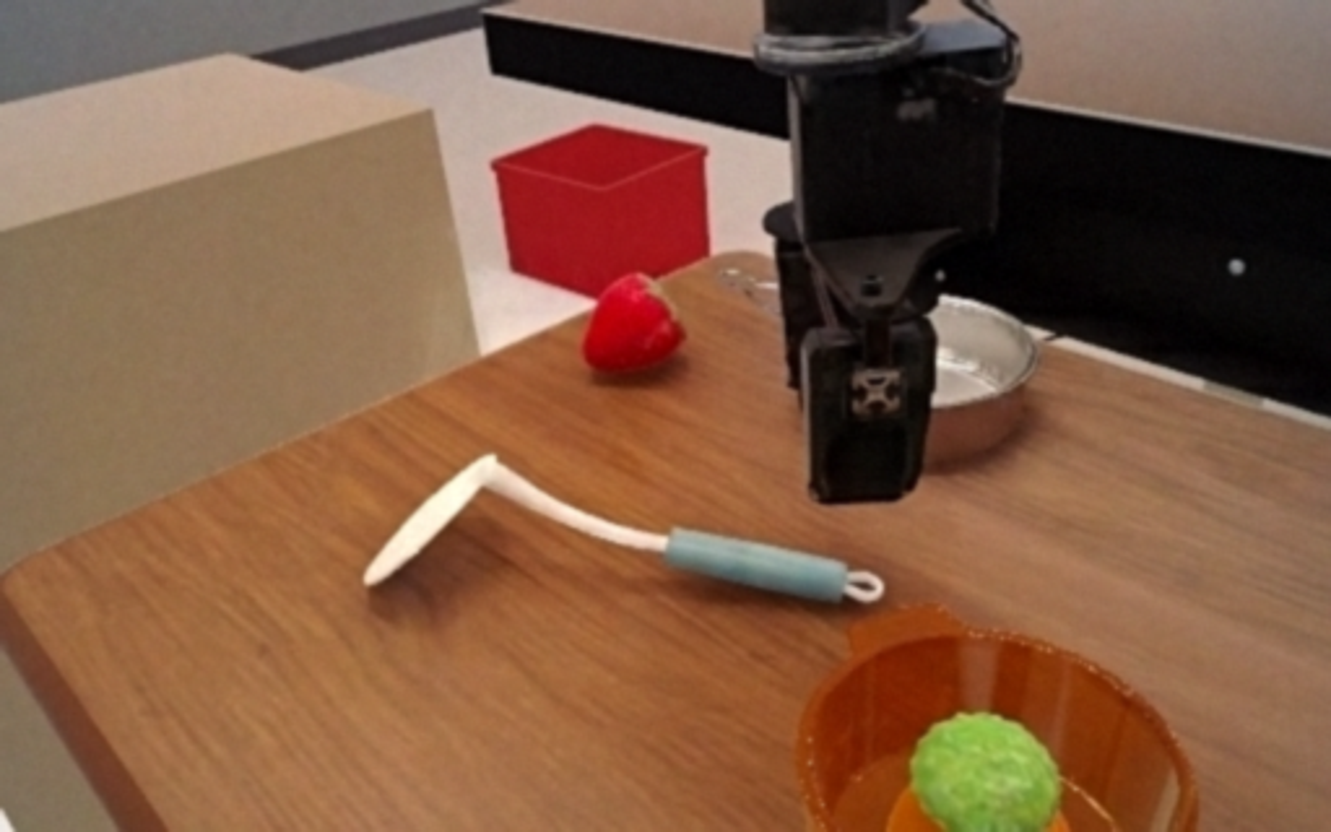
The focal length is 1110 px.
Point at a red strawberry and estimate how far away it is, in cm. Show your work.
Location: (653, 323)
Opposite edges: (587, 361), (668, 299)
Size in pixels = √((668 − 587)² + (361 − 299)²) = 102 px
Actual size ≈ 4.4 cm
Depth = focal length × actual size / size in pixels = 1110 × 4.4 / 102 = 47.9 cm
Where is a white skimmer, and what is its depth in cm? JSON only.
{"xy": [809, 575], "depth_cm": 34.5}
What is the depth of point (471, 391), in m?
0.488
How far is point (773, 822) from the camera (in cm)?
28.1
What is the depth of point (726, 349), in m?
0.504
